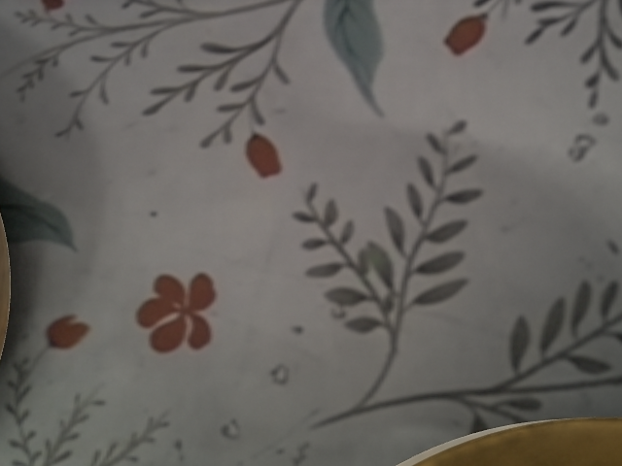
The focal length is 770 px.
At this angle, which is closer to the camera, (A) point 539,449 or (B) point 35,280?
(A) point 539,449

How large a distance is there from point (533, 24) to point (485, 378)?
7.5 centimetres

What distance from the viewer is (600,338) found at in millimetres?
149

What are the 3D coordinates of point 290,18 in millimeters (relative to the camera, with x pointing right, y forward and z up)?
(-5, 167, 46)

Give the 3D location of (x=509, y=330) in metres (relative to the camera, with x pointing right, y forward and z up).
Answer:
(0.039, 0.151, -0.019)

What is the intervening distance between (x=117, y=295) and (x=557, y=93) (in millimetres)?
100

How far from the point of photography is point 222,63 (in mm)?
166

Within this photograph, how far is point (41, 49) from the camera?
17.0cm

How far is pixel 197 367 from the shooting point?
153 millimetres

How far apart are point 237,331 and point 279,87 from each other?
2.06 inches

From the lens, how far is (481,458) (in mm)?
86

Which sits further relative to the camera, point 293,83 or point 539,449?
point 293,83

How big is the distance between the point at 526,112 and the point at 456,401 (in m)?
0.061

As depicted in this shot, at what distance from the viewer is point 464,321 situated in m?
0.151

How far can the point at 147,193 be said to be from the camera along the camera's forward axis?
0.161 metres

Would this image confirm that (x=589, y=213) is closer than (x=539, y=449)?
No

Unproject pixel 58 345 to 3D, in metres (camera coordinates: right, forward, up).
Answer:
(-0.051, 0.156, -0.023)

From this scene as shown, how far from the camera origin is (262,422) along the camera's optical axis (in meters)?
0.150

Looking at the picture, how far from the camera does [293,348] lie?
0.501 ft

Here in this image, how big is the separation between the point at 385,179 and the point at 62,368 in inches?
2.99
